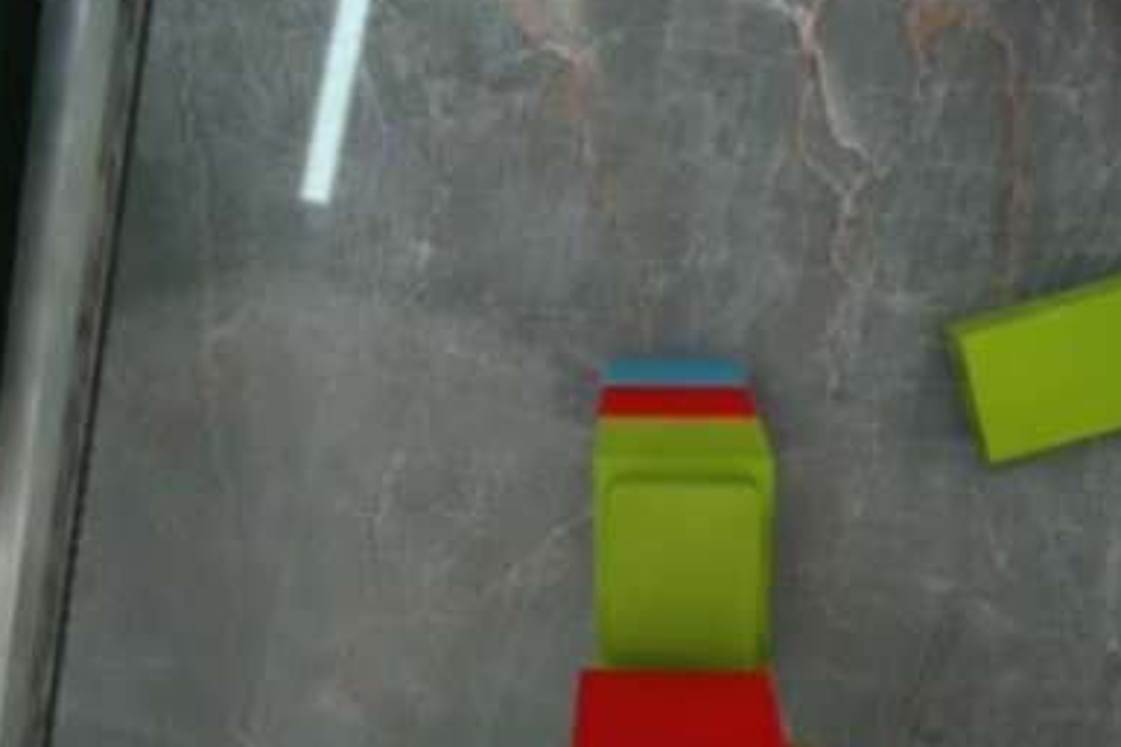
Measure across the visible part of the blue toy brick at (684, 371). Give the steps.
Physical size: about 3.2 cm
Opposite edges: (604, 370), (741, 373)
Apparent size = sqrt((741 - 604)^2 + (373 - 370)^2) = 137 px
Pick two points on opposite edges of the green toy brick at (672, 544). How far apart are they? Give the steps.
Physical size: about 3.1 cm
Opposite edges: (596, 544), (770, 544)
Apparent size = 770 - 596 = 174 px
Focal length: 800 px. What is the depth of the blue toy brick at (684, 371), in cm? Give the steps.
Depth = focal length * physical size / apparent size = 800 * 3.2 / 137 = 18.7 cm
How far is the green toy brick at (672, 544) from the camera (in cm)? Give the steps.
Depth = focal length * physical size / apparent size = 800 * 3.1 / 174 = 14.3 cm
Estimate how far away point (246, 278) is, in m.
0.19
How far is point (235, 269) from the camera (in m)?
0.19
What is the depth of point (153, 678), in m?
0.22
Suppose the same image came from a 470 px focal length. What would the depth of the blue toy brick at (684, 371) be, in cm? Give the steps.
Depth = focal length * physical size / apparent size = 470 * 3.2 / 137 = 11.0 cm
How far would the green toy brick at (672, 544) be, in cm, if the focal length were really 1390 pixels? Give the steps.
Depth = focal length * physical size / apparent size = 1390 * 3.1 / 174 = 24.8 cm
